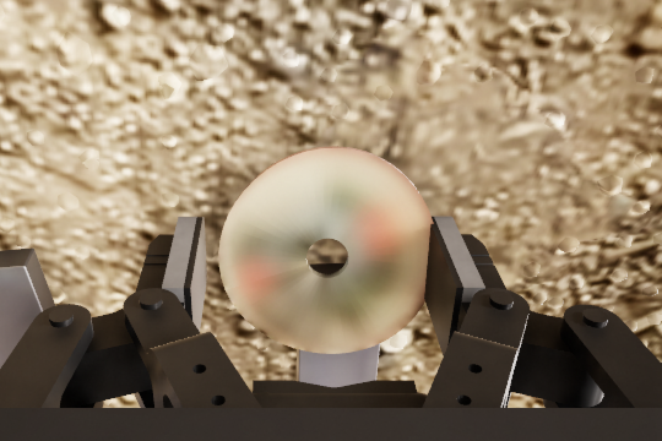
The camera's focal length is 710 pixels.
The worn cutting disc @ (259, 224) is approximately 2.2 in in width.
